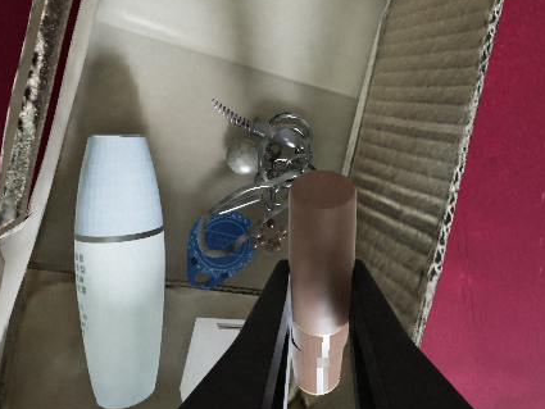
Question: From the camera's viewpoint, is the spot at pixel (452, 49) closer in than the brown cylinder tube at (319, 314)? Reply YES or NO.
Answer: NO

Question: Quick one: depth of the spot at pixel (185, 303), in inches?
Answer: About 6.5 in

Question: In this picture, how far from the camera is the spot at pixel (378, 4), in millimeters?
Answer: About 170 mm

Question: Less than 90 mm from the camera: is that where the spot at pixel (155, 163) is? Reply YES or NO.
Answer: NO

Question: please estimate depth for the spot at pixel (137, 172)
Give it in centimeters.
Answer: About 13.6 cm

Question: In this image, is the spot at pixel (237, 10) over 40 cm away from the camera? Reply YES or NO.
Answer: NO

